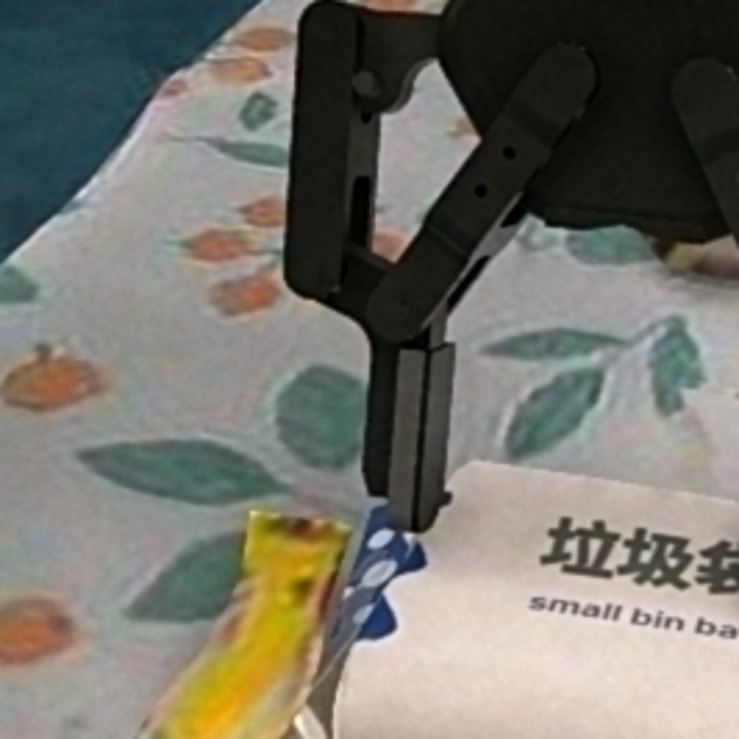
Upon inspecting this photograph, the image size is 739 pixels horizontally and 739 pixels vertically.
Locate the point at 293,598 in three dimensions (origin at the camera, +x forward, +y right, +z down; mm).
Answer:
(447, -16, 48)

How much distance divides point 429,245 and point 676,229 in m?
0.049

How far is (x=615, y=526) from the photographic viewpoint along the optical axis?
17.26 inches

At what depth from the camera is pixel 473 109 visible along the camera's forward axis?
1.364ft

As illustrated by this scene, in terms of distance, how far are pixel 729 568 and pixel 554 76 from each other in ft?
0.347

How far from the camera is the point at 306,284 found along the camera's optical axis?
426 millimetres

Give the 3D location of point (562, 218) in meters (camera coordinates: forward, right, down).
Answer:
(0.413, 0.037, -0.029)

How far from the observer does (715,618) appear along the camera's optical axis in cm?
41.3

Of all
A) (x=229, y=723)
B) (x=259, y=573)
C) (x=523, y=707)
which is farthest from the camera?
(x=259, y=573)

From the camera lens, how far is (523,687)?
398mm

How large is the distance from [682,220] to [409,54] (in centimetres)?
6.4

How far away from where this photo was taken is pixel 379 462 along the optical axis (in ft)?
1.413

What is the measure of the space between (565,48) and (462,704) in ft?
0.409

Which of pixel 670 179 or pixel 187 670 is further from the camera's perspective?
pixel 187 670

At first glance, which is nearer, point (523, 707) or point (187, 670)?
point (523, 707)

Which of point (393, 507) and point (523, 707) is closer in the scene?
point (523, 707)

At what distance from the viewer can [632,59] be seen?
405mm

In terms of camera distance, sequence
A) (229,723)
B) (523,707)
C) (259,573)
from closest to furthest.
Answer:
(523,707) < (229,723) < (259,573)

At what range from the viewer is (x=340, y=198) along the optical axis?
422 millimetres

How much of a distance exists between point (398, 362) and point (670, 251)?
0.566 feet

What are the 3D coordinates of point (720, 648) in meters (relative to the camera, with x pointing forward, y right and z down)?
(0.404, 0.067, 0.053)

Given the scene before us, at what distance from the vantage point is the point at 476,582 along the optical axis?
0.425 meters
